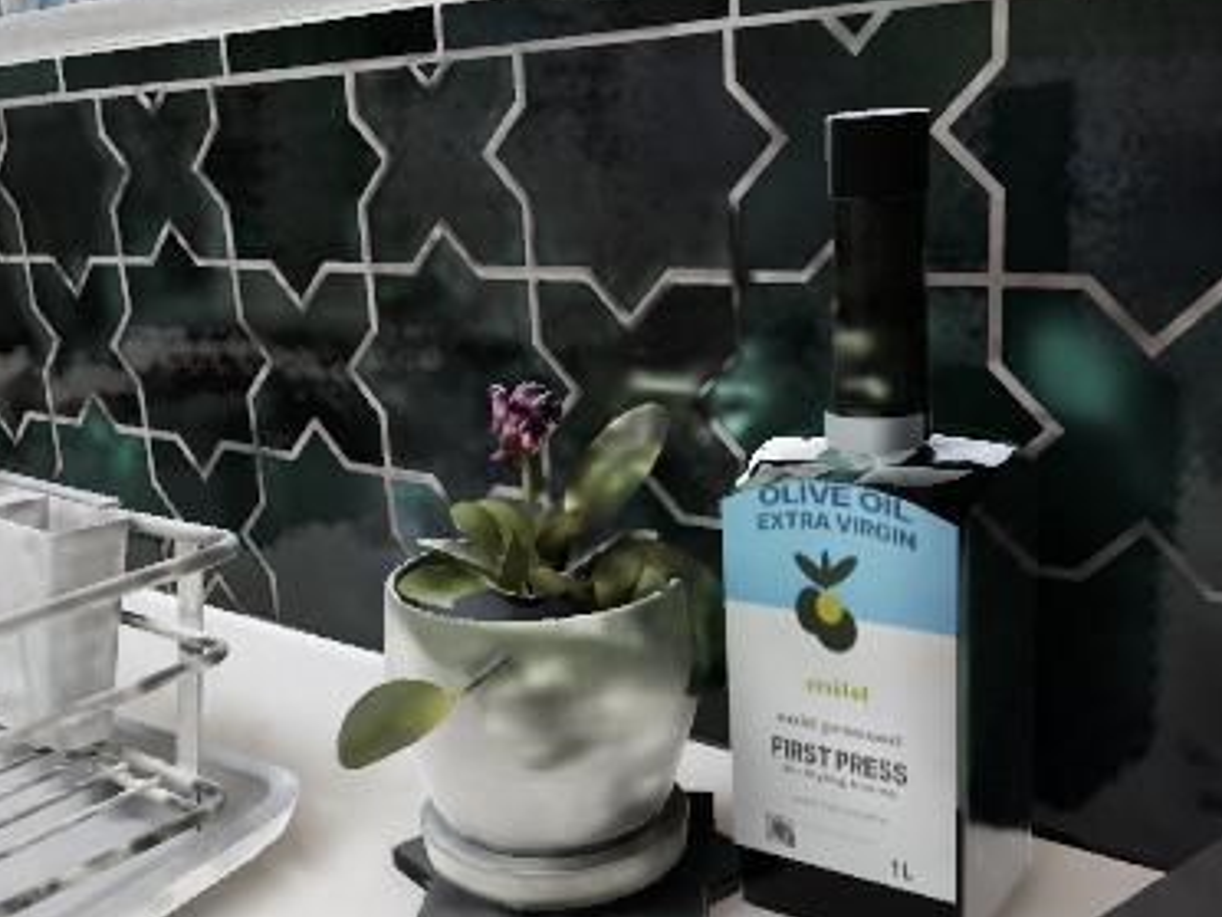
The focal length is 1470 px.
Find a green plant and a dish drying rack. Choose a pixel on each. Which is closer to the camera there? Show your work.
Green plant: at (497, 649), depth ~ 49.2 cm
Dish drying rack: at (188, 770), depth ~ 60.8 cm
Compare the depths: 49.2 < 60.8
Closer: green plant
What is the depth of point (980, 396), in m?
0.536
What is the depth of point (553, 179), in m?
0.645
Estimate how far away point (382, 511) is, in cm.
77.8
